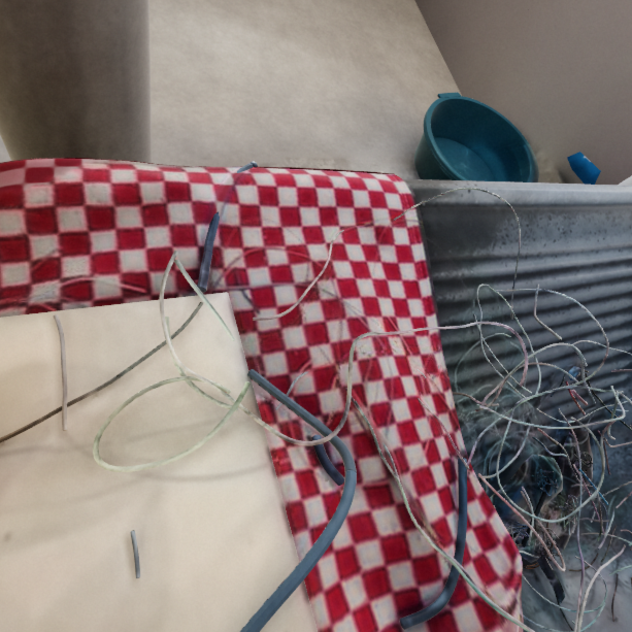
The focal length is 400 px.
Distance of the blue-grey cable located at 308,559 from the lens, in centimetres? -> 13.8cm
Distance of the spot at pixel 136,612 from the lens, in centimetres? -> 15.3cm
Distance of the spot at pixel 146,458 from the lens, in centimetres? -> 17.4cm
